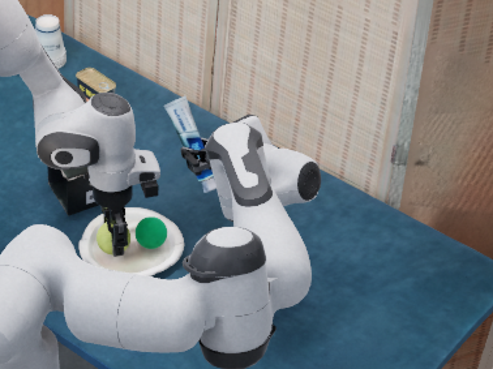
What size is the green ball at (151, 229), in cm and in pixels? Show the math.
Real size: about 6.3 cm
Endpoints: (151, 216), (151, 249)
Size in pixels = 249 - 216 = 33 px
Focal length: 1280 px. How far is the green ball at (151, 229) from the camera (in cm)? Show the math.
Distance from the camera = focal length * real size / size in pixels = 1280 * 6.3 / 33 = 244.4 cm
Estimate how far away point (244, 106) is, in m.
2.824
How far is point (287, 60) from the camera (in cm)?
267.1
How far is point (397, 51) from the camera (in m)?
2.456
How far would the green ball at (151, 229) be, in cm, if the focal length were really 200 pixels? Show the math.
Distance from the camera = focal length * real size / size in pixels = 200 * 6.3 / 33 = 38.2 cm
